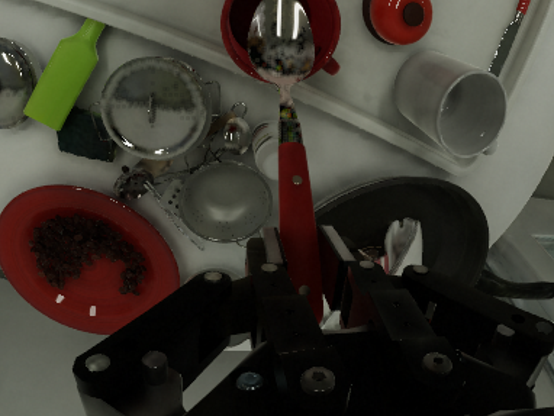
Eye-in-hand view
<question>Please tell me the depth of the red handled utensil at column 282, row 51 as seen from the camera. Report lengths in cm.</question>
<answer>around 21.2 centimetres</answer>
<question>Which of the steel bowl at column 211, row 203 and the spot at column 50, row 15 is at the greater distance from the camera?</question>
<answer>the steel bowl at column 211, row 203</answer>
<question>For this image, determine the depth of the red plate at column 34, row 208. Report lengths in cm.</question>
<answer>around 38.0 centimetres</answer>
